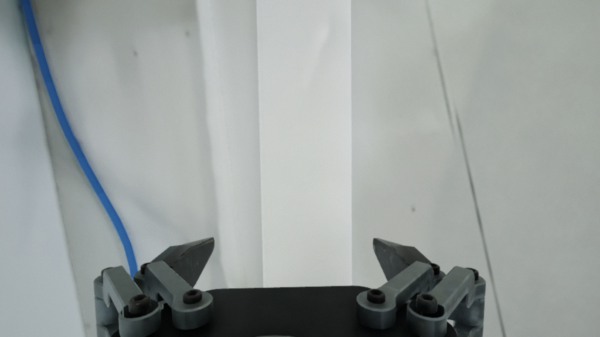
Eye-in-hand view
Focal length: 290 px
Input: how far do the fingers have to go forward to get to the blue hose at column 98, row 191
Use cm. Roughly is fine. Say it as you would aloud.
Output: Seventeen centimetres.
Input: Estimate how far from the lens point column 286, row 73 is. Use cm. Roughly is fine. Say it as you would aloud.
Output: Thirty-two centimetres.
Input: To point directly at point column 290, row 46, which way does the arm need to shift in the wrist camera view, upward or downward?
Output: Up.
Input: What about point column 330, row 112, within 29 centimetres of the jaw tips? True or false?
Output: True.
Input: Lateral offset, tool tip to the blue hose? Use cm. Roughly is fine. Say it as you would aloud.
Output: Twenty-five centimetres left.
